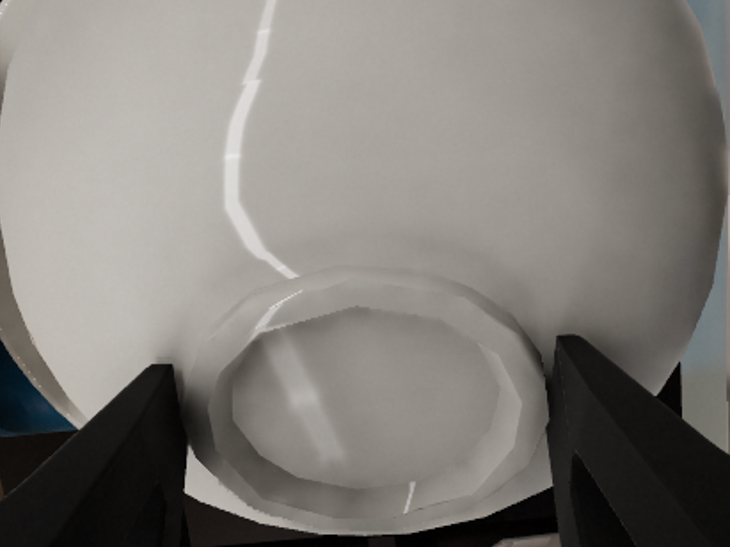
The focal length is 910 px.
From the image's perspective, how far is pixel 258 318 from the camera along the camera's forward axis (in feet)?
0.334

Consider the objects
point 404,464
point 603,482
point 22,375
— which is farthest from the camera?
point 22,375

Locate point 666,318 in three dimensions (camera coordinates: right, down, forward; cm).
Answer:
(3.9, 0.6, 11.8)

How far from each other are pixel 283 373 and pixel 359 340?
1.1 cm

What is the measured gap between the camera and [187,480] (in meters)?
0.131

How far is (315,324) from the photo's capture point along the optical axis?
0.107 metres

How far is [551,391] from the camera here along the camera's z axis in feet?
0.373

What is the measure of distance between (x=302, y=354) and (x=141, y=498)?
0.026 meters

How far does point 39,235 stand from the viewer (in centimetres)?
11.4

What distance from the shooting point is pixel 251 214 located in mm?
101

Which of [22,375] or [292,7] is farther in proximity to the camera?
[22,375]

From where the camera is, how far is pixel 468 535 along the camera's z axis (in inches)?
14.68

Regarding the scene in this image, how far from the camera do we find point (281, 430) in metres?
0.119

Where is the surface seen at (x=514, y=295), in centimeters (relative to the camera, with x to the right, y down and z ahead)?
(1.7, 0.3, 10.6)

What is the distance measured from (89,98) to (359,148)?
0.033 meters

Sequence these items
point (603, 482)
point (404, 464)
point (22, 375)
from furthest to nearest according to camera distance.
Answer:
point (22, 375), point (404, 464), point (603, 482)

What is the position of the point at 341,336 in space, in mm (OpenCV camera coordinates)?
(-3, 8, 108)

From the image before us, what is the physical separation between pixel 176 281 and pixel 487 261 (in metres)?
0.036

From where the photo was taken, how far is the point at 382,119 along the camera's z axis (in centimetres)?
9.8

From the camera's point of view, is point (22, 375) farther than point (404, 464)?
Yes

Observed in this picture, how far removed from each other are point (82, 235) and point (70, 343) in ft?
0.058
